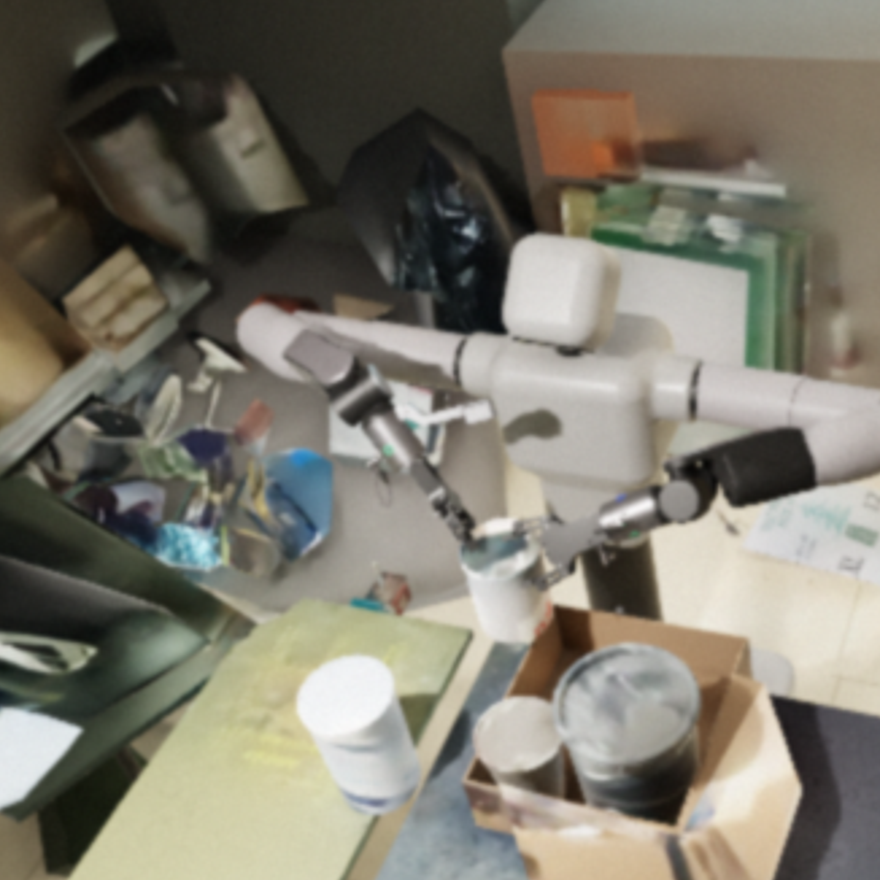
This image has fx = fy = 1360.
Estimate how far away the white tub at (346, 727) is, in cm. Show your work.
Actual size ≈ 23.4 cm
Edges: (334, 661), (384, 812)
Apparent size = √((384 − 334)² + (812 − 661)²) = 159 px
Depth = focal length × actual size / apparent size = 1360 × 23.4 / 159 = 200.2 cm
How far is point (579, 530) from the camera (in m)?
1.83
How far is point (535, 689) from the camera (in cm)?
204.4
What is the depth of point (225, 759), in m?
2.08
